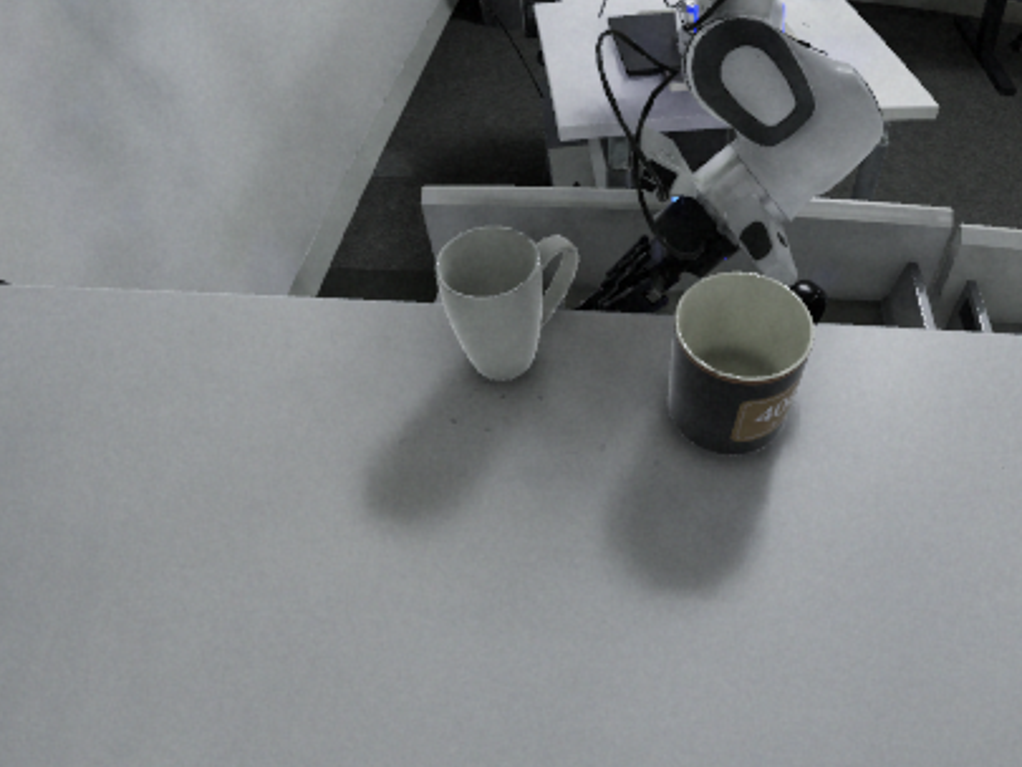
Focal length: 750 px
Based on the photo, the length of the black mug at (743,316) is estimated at 5 inches.
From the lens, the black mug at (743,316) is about 20 inches away.
